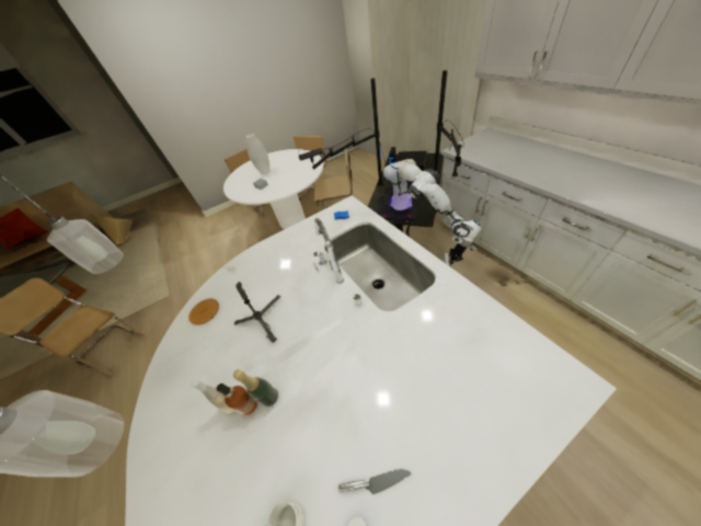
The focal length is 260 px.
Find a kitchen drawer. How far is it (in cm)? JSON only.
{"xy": [512, 195], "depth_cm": 212.6}
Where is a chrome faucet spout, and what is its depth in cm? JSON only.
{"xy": [320, 227], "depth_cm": 135.9}
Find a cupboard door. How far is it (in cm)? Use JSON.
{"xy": [549, 248], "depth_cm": 209.1}
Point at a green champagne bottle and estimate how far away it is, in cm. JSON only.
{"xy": [259, 393], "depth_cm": 105.9}
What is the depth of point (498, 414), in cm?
101.8
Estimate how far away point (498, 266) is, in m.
2.616
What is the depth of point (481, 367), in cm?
114.3
